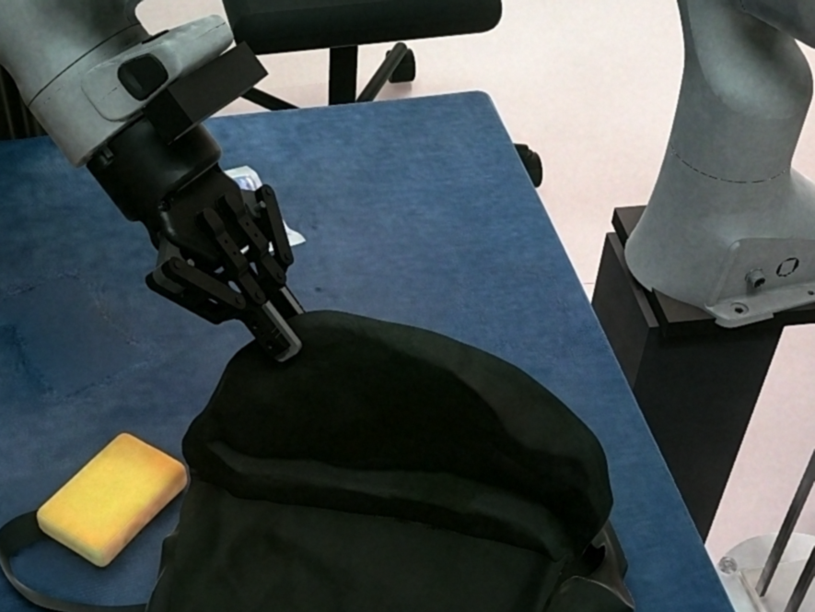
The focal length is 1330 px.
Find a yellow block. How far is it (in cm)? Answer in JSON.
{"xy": [91, 525], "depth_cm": 104.8}
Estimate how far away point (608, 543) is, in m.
1.029
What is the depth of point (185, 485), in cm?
110.8
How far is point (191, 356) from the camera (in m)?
1.220
